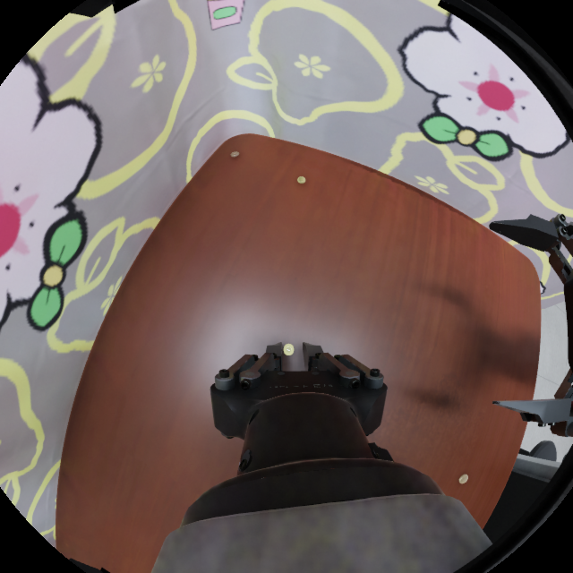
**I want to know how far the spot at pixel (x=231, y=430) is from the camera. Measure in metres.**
0.100 metres

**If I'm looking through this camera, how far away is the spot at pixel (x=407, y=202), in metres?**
0.293 metres

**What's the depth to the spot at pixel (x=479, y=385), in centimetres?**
21.1 centimetres

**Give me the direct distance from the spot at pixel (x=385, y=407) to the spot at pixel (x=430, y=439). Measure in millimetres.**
74 millimetres

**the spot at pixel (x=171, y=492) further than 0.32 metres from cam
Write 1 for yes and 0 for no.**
0

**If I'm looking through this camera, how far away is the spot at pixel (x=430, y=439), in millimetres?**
194 millimetres

